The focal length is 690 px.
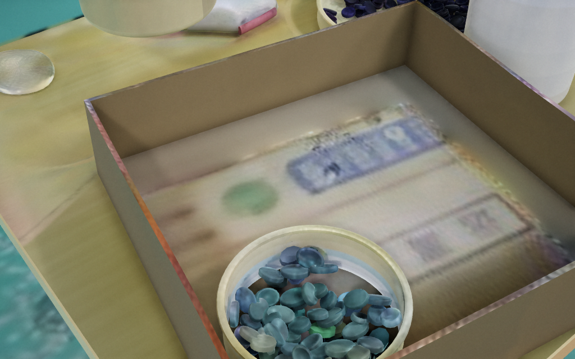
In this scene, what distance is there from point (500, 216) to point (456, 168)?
0.201 ft

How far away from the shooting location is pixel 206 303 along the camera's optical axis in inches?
18.65

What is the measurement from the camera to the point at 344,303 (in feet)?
1.472

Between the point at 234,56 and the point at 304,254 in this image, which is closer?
the point at 304,254

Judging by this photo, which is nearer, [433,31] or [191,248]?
[191,248]

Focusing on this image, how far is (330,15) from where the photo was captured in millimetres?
746

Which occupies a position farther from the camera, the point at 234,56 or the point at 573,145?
the point at 234,56

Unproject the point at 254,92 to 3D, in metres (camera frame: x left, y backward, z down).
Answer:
(0.030, -0.617, -0.077)

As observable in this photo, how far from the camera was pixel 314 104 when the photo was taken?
64.4 centimetres

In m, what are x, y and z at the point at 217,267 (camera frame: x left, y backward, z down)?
(0.051, -0.498, 0.064)

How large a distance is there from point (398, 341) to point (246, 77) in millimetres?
285

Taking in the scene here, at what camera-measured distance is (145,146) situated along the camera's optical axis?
59.3cm

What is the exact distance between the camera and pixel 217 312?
1.402 feet

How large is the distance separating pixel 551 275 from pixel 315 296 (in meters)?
0.146

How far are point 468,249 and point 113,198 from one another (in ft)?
0.908

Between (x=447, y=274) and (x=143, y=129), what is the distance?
0.899ft

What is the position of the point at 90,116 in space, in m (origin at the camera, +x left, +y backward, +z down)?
(0.151, -0.531, -0.049)

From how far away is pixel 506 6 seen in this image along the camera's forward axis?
582 mm

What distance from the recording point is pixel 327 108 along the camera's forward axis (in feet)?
2.098

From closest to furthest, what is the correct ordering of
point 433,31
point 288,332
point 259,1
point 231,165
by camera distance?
1. point 288,332
2. point 231,165
3. point 433,31
4. point 259,1

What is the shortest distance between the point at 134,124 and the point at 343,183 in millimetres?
180

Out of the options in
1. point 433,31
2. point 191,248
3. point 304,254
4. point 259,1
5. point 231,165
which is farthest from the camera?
point 259,1

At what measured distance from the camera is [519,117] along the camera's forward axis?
22.35 inches
